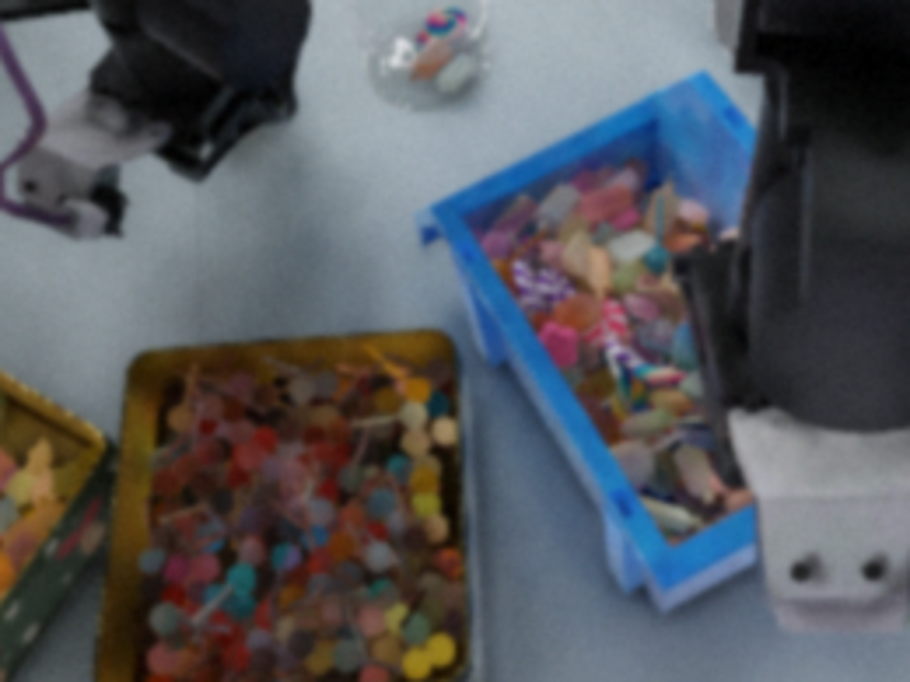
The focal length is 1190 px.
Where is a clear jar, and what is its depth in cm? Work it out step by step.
Location: (453, 75)
Endpoints: (357, 40), (489, 14)
Size in the image = sqrt((489 - 357)^2 + (40 - 14)^2) = 135 px
True size: about 7.8 cm
Depth = focal length * true size / size in the image = 1190 * 7.8 / 135 = 68.8 cm
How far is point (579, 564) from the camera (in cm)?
57.5
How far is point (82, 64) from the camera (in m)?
0.789
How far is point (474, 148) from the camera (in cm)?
71.0
